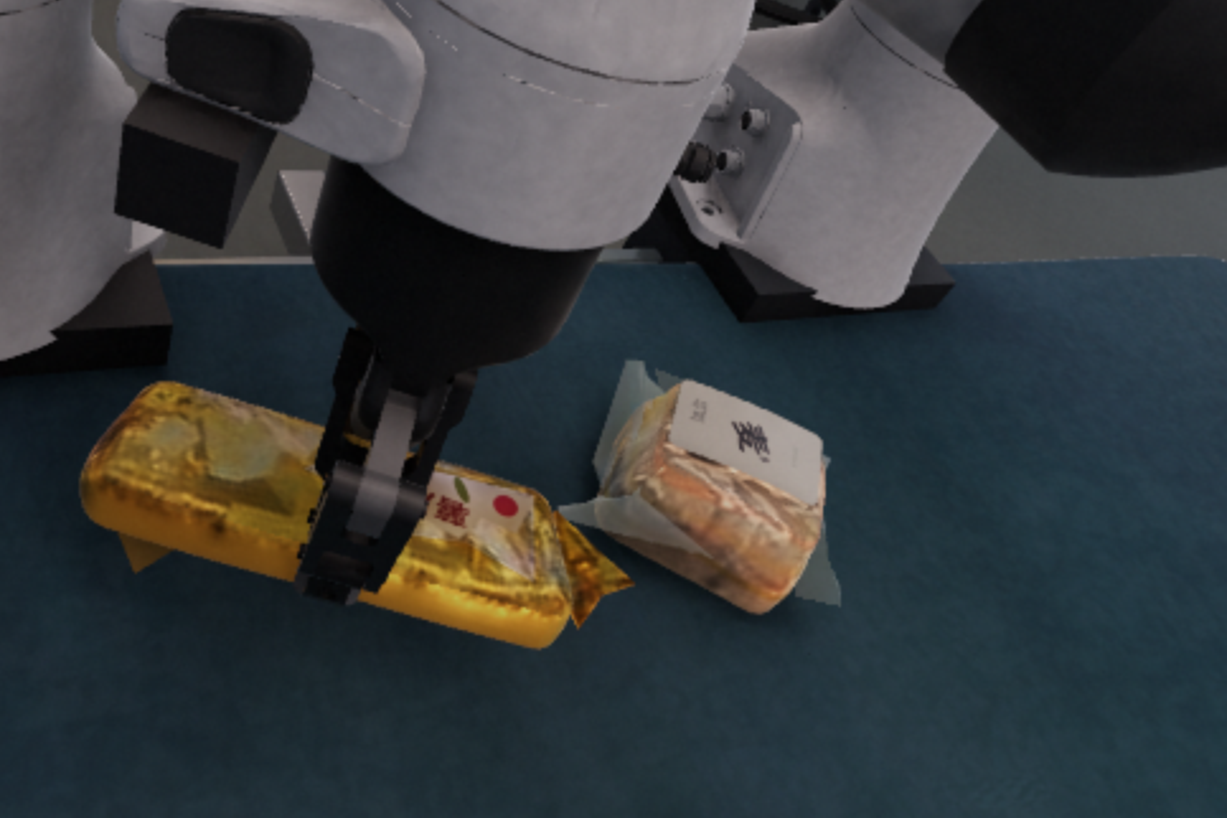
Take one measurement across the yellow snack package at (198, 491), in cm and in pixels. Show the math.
Actual size ≈ 5.6 cm
Edges: (181, 551), (226, 396)
Apparent size = √((226 - 181)² + (551 - 396)²) = 161 px
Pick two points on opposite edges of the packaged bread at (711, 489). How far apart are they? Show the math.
Actual size ≈ 11.3 cm
Edges: (599, 438), (825, 541)
Apparent size = √((825 - 599)² + (541 - 438)²) = 248 px
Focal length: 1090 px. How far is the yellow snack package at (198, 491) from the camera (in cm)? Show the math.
Distance from the camera = focal length × actual size / apparent size = 1090 × 5.6 / 161 = 37.9 cm
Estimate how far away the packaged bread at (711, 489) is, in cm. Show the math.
Distance from the camera = focal length × actual size / apparent size = 1090 × 11.3 / 248 = 49.7 cm
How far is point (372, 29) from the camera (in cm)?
21.9
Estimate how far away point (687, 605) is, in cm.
48.6
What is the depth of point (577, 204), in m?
0.239
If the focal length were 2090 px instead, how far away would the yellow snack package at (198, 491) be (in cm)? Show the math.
Distance from the camera = focal length × actual size / apparent size = 2090 × 5.6 / 161 = 72.7 cm
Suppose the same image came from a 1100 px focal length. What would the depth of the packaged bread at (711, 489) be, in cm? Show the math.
Distance from the camera = focal length × actual size / apparent size = 1100 × 11.3 / 248 = 50.1 cm
